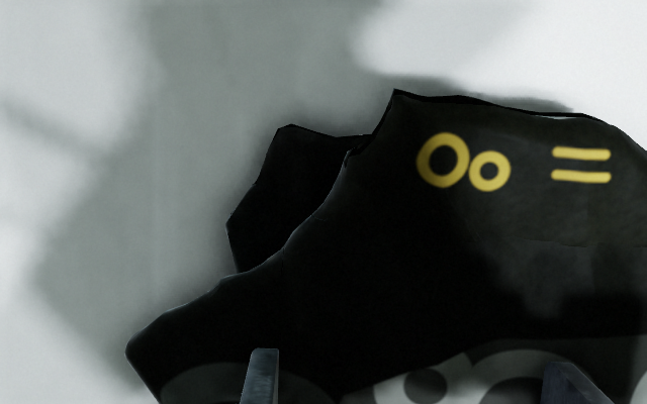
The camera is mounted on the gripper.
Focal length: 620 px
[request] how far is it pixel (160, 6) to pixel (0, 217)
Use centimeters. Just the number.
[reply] 7.6
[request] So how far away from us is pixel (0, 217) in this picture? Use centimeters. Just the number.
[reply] 18.0
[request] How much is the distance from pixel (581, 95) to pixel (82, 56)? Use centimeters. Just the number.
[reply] 14.2
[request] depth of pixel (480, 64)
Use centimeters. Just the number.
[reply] 17.6
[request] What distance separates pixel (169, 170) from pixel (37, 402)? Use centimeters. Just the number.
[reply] 8.3
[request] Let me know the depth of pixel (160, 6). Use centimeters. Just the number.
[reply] 17.1
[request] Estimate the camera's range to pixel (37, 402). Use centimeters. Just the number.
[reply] 19.0
